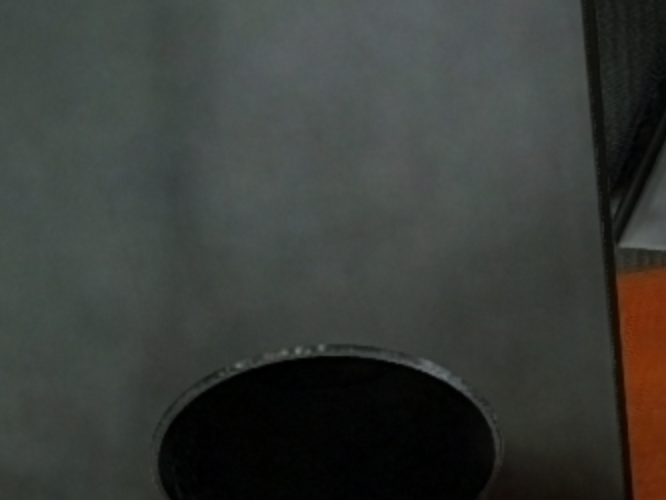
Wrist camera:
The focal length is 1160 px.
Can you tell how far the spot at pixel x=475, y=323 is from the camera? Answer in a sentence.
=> The range from the camera to the spot at pixel x=475, y=323 is 224 mm.
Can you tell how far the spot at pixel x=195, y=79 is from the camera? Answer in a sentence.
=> The range from the camera to the spot at pixel x=195, y=79 is 181 mm.
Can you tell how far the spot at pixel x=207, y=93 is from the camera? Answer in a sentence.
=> The range from the camera to the spot at pixel x=207, y=93 is 183 mm.
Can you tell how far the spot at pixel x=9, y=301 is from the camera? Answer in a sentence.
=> The range from the camera to the spot at pixel x=9, y=301 is 213 mm.
